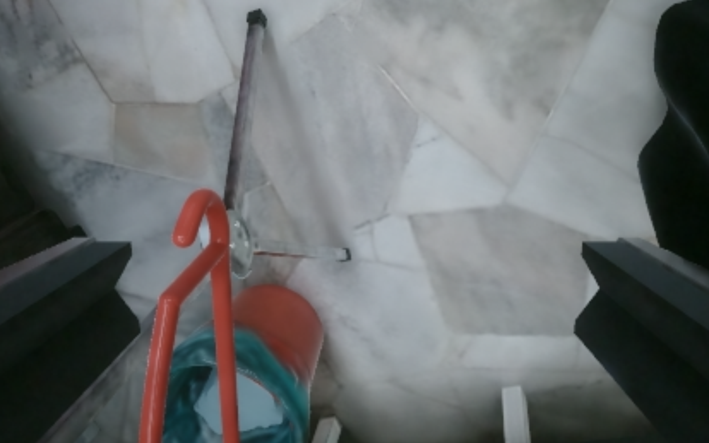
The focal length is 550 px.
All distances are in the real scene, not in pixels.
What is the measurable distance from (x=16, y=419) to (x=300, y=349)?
905mm

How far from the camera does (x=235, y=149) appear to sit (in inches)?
27.66

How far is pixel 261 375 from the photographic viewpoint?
824 mm

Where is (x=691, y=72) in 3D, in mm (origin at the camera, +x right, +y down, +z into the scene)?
(368, -163, 592)

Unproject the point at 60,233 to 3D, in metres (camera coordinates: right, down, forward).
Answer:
(-0.541, 0.023, 1.026)

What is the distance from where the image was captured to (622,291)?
0.095 m

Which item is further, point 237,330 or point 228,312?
point 237,330

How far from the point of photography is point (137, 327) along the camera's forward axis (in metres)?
0.116

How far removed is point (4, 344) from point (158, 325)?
0.117 m

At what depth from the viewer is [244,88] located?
2.475 feet

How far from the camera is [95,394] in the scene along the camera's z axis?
41.9cm

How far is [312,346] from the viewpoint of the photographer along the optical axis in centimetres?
101.0

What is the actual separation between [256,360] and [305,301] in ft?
0.778

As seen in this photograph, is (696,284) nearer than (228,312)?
Yes

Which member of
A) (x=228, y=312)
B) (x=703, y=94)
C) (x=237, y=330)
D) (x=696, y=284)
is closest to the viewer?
(x=696, y=284)

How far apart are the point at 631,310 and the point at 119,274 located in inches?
3.88

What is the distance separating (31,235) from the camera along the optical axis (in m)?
0.972
